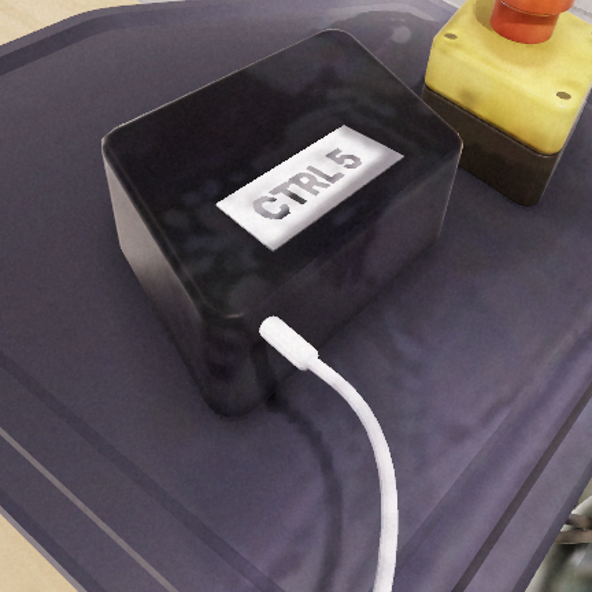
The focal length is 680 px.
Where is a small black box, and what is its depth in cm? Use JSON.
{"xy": [313, 195], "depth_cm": 22.6}
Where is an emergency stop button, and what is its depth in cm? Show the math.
Pixel: (518, 21)
Edges: (439, 31), (586, 101)
Size in the image = √((586 - 439)² + (101 - 31)²) = 163 px
True size ≈ 7.5 cm
Distance = focal length × true size / size in the image = 680 × 7.5 / 163 = 31.3 cm
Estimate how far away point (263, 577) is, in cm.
19.2
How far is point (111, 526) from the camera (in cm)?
20.1
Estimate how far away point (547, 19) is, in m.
0.31
